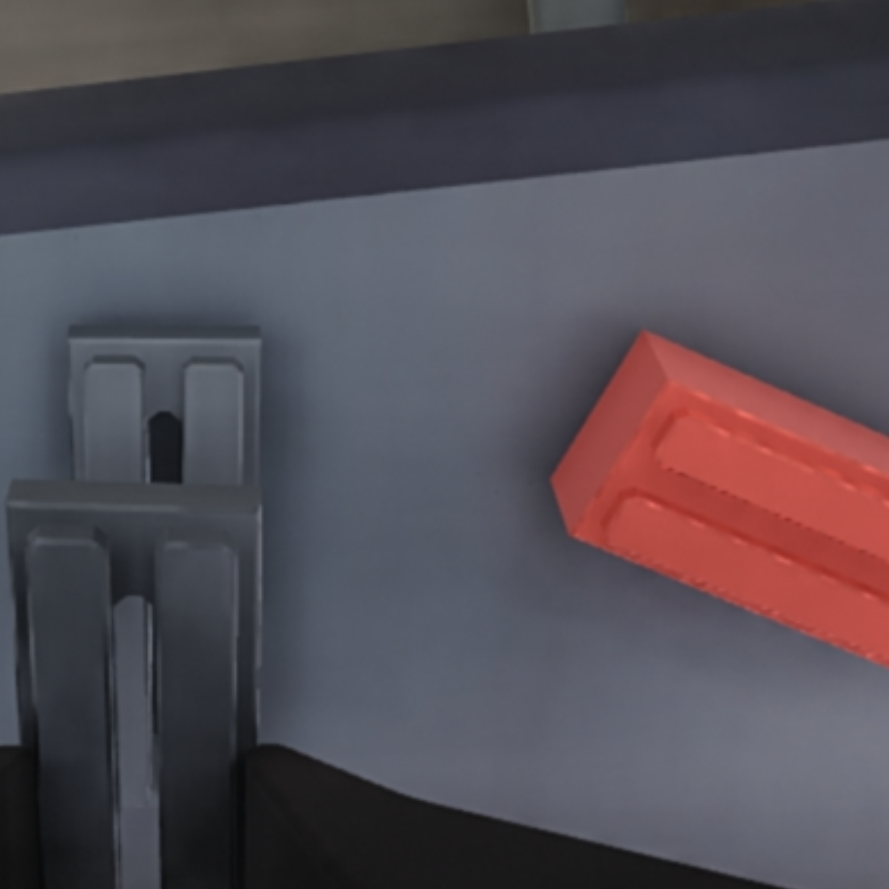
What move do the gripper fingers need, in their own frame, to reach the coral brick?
Right by 2.2 inches / up by 0.7 inches / forward by 0.8 inches

